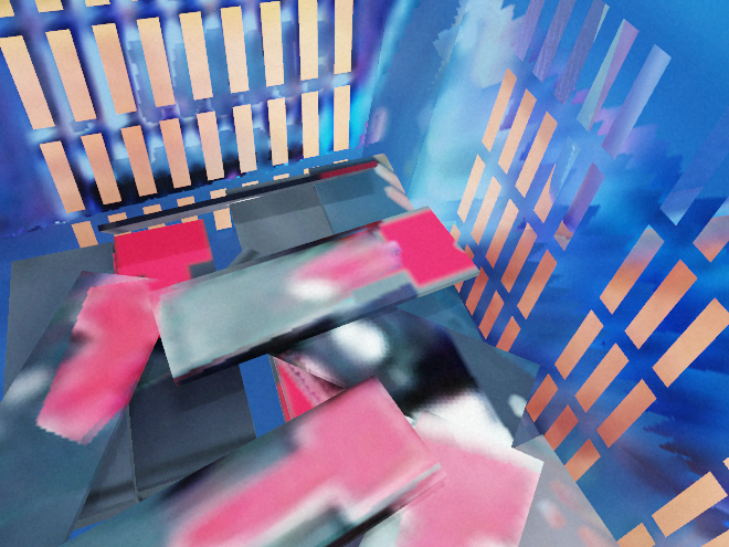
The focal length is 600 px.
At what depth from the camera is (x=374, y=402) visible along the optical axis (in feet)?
0.329

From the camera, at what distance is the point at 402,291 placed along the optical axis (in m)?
0.119

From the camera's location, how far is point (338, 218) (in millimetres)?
138

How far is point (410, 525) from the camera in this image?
9.0 cm

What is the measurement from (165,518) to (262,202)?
73 millimetres

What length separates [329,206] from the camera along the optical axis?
14.0 cm

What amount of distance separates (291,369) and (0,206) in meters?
0.076

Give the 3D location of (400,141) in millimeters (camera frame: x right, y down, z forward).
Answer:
(10, -34, 156)

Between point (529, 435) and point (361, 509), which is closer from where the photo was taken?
point (361, 509)

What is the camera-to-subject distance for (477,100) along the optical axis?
4.97 inches

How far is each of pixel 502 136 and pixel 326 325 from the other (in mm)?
53

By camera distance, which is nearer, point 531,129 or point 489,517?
point 489,517

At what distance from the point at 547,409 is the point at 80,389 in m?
0.089

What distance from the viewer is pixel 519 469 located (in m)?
0.095

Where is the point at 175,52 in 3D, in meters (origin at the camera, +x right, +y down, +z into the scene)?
(-0.038, -0.045, 0.122)

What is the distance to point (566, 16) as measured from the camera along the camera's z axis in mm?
166

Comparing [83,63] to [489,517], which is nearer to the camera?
[489,517]

